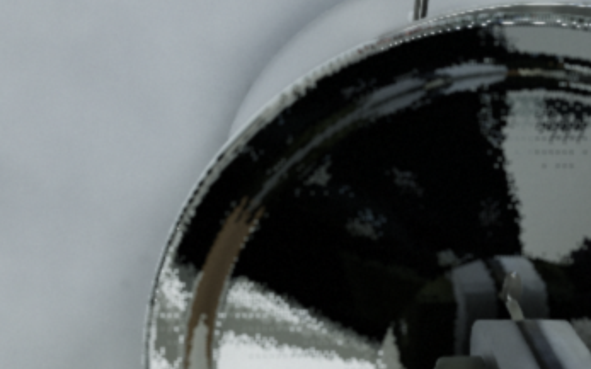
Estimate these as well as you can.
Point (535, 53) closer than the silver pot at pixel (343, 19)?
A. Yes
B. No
A.
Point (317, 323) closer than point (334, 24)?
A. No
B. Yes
B.
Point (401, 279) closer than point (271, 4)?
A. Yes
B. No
A.
